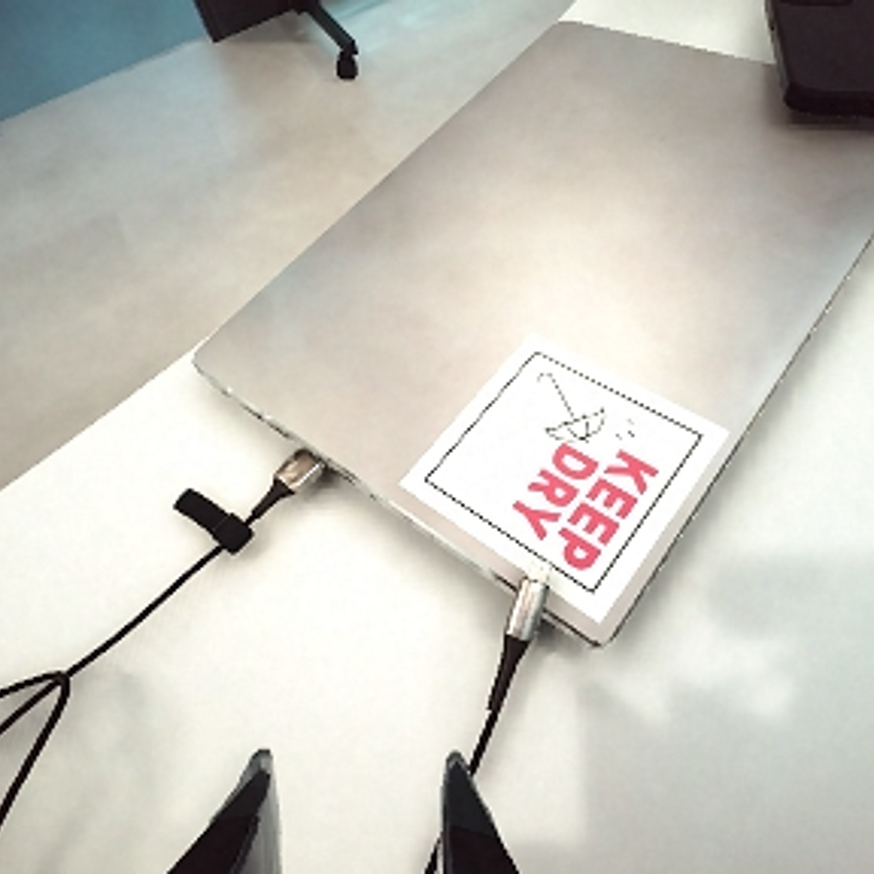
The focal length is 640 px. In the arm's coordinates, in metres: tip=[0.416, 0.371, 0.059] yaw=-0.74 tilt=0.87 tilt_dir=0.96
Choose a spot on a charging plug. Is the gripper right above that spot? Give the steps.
Charging plug: at (523, 626)
Spot straight below the gripper: (461, 814)
Gap right in the image ≈ 0.026 m
Gap up in the image ≈ 0.053 m
Image right, in the arm's axes = (cos(yaw), sin(yaw)) = (cos(-0.74), sin(-0.74)) = (0.738, -0.674)
Image up, in the arm's axes = (-sin(yaw), cos(yaw)) = (0.674, 0.738)
Move = gap right × image right + gap up × image up = 0.026 × (0.738, -0.674) + 0.053 × (0.674, 0.738) = (0.055, 0.022) m
Goal = tip + move = (0.416, 0.371) + (0.055, 0.022) = (0.471, 0.393) m
Length of the move = √(0.055² + 0.022²) = 0.059 m
Lined up (within 0.02 m)? 0.059 ≥ 0.02, so no
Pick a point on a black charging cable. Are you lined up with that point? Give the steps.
Black charging cable: at (213, 520)
Spot straight below the gripper: (461, 814)
Gap right in the image ≈ -0.101 m
Gap up in the image ≈ 0.112 m
Image right, in the arm's axes = (cos(yaw), sin(yaw)) = (cos(-0.74), sin(-0.74)) = (0.738, -0.674)
Image up, in the arm's axes = (-sin(yaw), cos(yaw)) = (0.674, 0.738)
Move = gap right × image right + gap up × image up = -0.101 × (0.738, -0.674) + 0.112 × (0.674, 0.738) = (0.001, 0.151) m
Goal = tip + move = (0.416, 0.371) + (0.001, 0.151) = (0.417, 0.522) m
Length of the move = √(0.001² + 0.151²) = 0.151 m
Lined up (within 0.02 m)? 0.151 ≥ 0.02, so no
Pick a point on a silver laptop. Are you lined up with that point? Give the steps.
Silver laptop: at (556, 232)
Spot straight below the gripper: (461, 814)
Gap right in the image ≈ 0.063 m
Gap up in the image ≈ 0.240 m
Image right, in the arm's axes = (cos(yaw), sin(yaw)) = (cos(-0.74), sin(-0.74)) = (0.738, -0.674)
Image up, in the arm's axes = (-sin(yaw), cos(yaw)) = (0.674, 0.738)
Move = gap right × image right + gap up × image up = 0.063 × (0.738, -0.674) + 0.240 × (0.674, 0.738) = (0.208, 0.135) m
Goal = tip + move = (0.416, 0.371) + (0.208, 0.135) = (0.624, 0.506) m
Length of the move = √(0.208² + 0.135²) = 0.248 m
Lined up (within 0.02 m)? 0.248 ≥ 0.02, so no
